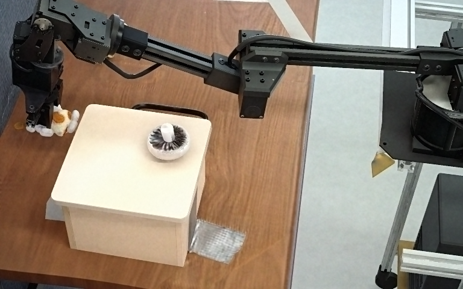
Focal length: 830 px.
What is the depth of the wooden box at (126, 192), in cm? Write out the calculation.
Physical size ≈ 17.3 cm
Endpoints: (116, 255), (140, 110)
Size in the image = √((140 − 116)² + (255 − 110)²) = 147 px
Depth = focal length × physical size / size in the image = 830 × 17.3 / 147 = 97.7 cm
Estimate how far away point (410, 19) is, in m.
1.237
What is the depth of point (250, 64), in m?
0.949
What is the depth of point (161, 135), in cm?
93.2
